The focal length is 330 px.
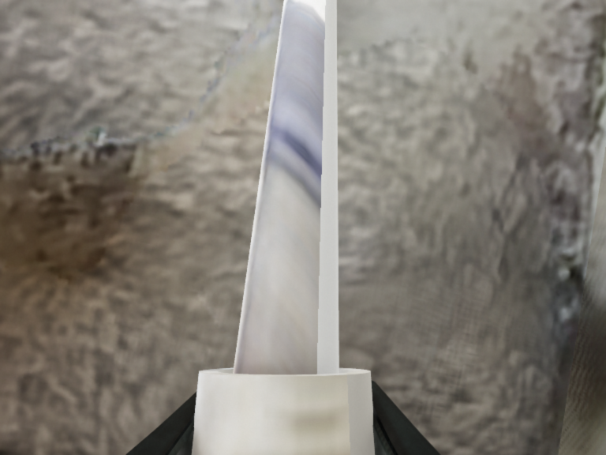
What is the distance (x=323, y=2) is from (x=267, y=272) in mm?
126

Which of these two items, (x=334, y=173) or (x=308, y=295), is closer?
(x=308, y=295)

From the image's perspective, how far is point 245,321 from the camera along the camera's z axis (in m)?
0.081

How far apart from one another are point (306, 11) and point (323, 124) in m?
0.063

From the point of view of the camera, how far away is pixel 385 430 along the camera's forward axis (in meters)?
0.067

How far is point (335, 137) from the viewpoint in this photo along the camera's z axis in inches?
4.53

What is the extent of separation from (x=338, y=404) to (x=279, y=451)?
0.043 ft

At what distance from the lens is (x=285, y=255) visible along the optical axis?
0.084 m

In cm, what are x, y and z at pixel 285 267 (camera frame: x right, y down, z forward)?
(-0.4, 1.0, 8.2)

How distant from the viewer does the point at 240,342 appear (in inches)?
3.13

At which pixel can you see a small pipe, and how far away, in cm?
(291, 323), 7.5 cm

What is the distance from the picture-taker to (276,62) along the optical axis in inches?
5.22

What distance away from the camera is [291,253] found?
84 mm

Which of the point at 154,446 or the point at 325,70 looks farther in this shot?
the point at 325,70

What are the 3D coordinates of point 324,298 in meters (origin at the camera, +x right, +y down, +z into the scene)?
(0.005, 0.017, 0.082)

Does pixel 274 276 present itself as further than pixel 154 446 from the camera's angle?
Yes

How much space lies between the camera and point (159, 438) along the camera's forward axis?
0.064 m

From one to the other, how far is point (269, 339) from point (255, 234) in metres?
0.031
